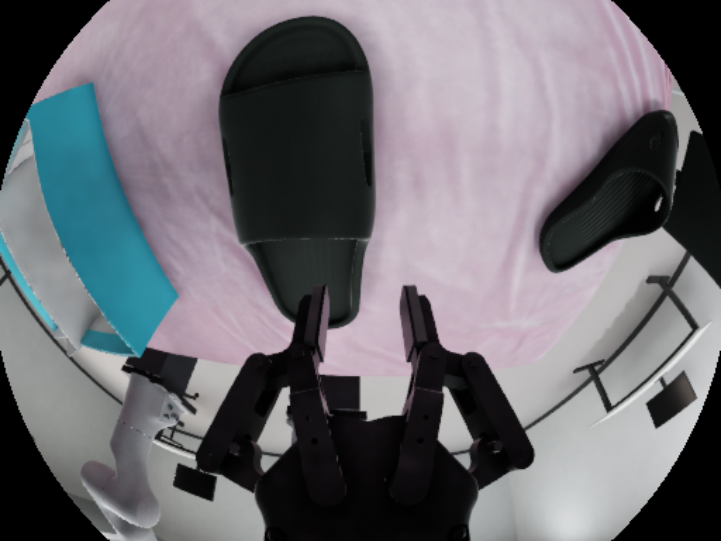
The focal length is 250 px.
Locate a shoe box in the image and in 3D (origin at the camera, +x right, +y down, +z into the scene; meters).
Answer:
[86, 213], at (-0.247, -0.051, 0.128)

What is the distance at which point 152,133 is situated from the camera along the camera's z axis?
0.146m

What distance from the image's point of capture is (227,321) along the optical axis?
0.296m

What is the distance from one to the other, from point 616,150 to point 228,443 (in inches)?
13.98

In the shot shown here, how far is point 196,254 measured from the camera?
0.229 metres

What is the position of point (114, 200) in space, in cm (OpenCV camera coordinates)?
(-24.7, -7.0, 16.3)

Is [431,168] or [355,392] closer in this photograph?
[431,168]

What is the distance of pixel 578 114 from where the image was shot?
13.4cm

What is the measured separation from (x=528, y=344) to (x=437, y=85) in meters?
0.389

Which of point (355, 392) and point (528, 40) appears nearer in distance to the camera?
point (528, 40)

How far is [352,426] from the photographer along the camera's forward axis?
0.272 ft

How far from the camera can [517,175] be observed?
7.02 inches

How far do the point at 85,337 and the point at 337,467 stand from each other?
0.425m

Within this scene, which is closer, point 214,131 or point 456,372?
point 456,372

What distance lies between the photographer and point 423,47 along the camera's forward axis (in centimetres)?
12.2

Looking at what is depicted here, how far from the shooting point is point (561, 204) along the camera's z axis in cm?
18.5

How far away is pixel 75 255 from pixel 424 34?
0.323m

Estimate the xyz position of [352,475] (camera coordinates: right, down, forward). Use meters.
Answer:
(-0.003, 0.071, 0.068)

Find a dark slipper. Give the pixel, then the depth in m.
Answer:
(286,100), 0.112 m
